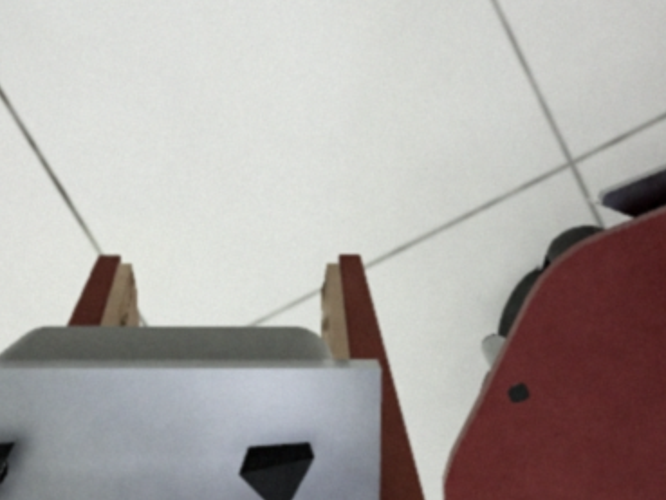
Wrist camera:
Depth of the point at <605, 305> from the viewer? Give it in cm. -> about 52.9 cm
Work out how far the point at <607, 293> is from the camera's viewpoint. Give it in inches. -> about 20.8 in
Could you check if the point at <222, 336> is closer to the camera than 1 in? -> nope
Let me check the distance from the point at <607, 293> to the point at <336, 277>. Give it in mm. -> about 427 mm
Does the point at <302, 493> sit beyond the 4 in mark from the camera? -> nope
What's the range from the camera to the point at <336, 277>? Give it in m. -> about 0.133 m
